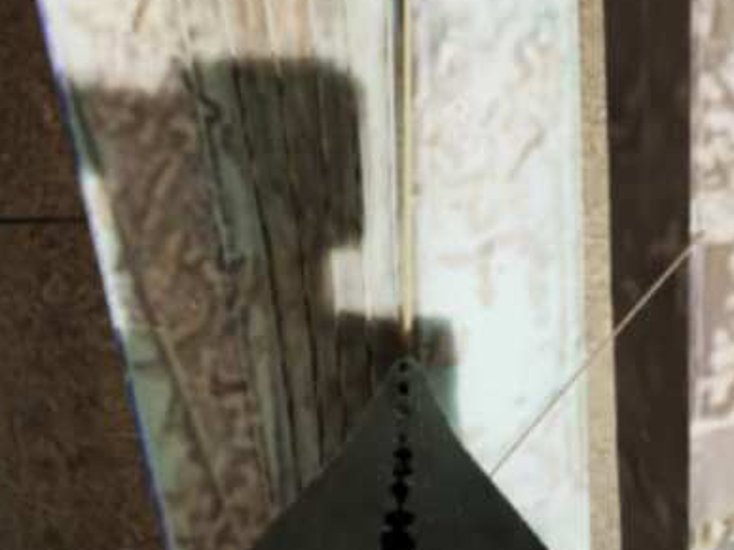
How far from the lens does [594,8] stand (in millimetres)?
563

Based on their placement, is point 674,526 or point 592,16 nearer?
point 674,526

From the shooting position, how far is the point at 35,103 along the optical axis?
0.58 meters

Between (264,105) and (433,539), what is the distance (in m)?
0.10

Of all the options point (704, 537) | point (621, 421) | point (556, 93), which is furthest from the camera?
point (621, 421)

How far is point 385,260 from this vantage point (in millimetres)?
104

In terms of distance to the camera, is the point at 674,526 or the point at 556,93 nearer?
the point at 556,93

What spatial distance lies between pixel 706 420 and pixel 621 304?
0.155 ft

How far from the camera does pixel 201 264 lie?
0.385ft

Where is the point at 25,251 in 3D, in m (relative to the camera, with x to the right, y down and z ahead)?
(-0.480, -0.032, 0.616)

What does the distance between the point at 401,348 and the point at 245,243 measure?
50 mm

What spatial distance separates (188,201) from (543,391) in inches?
4.48

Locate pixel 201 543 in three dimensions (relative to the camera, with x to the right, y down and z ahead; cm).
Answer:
(-5.2, 8.8, 13.1)

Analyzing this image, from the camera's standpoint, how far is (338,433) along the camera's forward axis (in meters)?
0.11

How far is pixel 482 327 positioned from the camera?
10.4cm

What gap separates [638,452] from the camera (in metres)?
0.14

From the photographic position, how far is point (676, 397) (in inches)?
4.51
